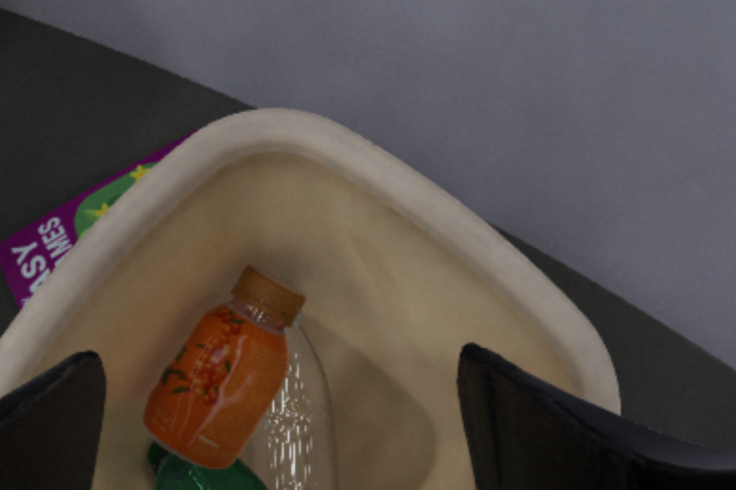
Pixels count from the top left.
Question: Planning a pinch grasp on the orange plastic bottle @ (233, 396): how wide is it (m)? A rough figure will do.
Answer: 0.06 metres, roughly.

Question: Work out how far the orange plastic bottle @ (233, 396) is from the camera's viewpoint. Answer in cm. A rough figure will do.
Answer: 35 centimetres or so.

